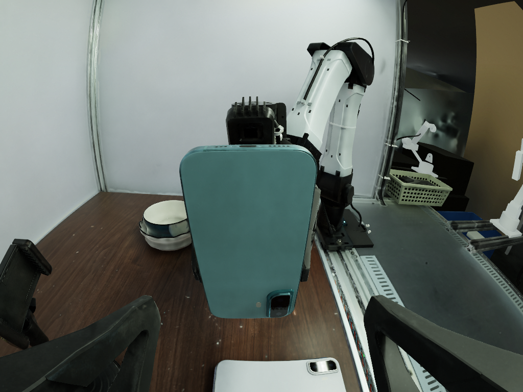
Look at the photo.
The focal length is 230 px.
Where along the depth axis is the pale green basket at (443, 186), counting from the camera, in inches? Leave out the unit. 28.7
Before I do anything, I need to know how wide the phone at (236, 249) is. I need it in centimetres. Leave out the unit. 7.0
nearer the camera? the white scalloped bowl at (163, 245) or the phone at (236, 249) phone
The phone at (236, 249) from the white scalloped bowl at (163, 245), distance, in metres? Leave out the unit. 0.349
